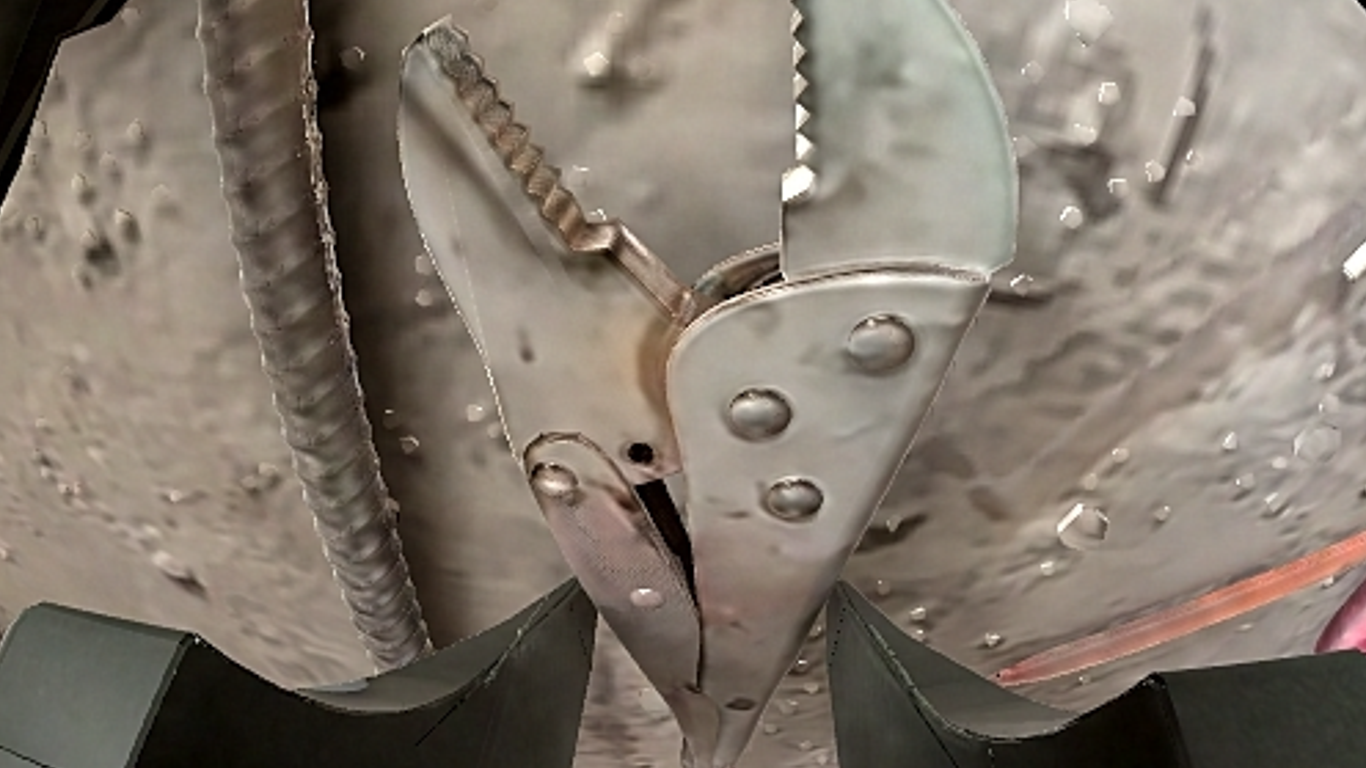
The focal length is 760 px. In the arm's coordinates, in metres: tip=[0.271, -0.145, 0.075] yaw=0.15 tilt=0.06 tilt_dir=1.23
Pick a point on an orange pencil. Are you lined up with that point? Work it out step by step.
Orange pencil: pixel (1025, 670)
Going straight down, the gripper lands at: (711, 475)
Offset right in the picture ~ 0.094 m
Offset up in the picture ~ -0.076 m
Picture right, in the arm's axes = (cos(yaw), sin(yaw)) = (cos(0.15), sin(0.15)) = (0.989, 0.149)
Picture up, in the arm's axes = (-sin(yaw), cos(yaw)) = (-0.149, 0.989)
Move = offset right * picture right + offset up * picture up = 0.094 * (0.989, 0.149) + (-0.076) * (-0.149, 0.989) = (0.104, -0.061) m
Goal = tip + move = (0.271, -0.145) + (0.104, -0.061) = (0.375, -0.206) m
Distance to move = sqrt(0.104**2 + (-0.061)**2) = 0.121 m
Lined up (within 0.02 m)? 0.121 >= 0.02, so no
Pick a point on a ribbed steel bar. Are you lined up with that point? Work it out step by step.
Ribbed steel bar: pixel (296, 348)
Going straight down, the gripper lands at: (711, 475)
Offset right in the picture ~ -0.073 m
Offset up in the picture ~ 0.046 m
Picture right, in the arm's axes = (cos(yaw), sin(yaw)) = (cos(0.15), sin(0.15)) = (0.989, 0.149)
Picture up, in the arm's axes = (-sin(yaw), cos(yaw)) = (-0.149, 0.989)
Move = offset right * picture right + offset up * picture up = -0.073 * (0.989, 0.149) + 0.046 * (-0.149, 0.989) = (-0.079, 0.035) m
Goal = tip + move = (0.271, -0.145) + (-0.079, 0.035) = (0.192, -0.110) m
Distance to move = sqrt((-0.079)**2 + 0.035**2) = 0.086 m
Lined up (within 0.02 m)? 0.086 >= 0.02, so no
